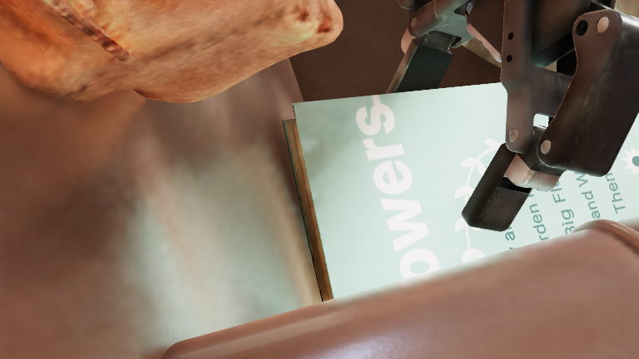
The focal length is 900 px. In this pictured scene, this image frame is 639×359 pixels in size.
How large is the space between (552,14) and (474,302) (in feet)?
0.51

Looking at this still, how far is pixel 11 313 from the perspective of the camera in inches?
6.73

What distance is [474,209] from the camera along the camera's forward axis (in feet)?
1.19

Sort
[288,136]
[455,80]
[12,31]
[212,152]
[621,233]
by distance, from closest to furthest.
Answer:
[12,31]
[621,233]
[212,152]
[288,136]
[455,80]

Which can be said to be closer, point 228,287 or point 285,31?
point 285,31

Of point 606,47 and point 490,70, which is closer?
point 606,47

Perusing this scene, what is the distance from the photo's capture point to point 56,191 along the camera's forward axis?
20.6 centimetres

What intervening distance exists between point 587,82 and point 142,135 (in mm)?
153

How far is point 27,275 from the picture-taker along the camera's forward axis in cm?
18.1

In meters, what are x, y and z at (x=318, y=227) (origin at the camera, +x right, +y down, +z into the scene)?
(-0.001, 0.021, 0.402)

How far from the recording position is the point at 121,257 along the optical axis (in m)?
0.22

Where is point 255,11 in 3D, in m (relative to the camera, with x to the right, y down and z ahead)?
(-0.017, -0.044, 0.236)

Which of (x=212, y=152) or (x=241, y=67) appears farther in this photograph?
(x=212, y=152)

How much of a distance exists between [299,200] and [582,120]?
0.14m

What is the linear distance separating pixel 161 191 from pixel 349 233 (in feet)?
0.42

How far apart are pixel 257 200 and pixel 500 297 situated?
0.550 feet

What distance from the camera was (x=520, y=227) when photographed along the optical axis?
417 millimetres

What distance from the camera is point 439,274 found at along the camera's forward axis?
0.795ft

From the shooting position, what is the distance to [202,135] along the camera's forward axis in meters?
0.36

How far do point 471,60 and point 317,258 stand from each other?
0.22 meters

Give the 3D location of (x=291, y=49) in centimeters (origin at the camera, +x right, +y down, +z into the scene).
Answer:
(-0.8, -3.7, 25.9)

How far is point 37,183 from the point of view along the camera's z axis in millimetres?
201

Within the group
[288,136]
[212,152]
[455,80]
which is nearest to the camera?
[212,152]
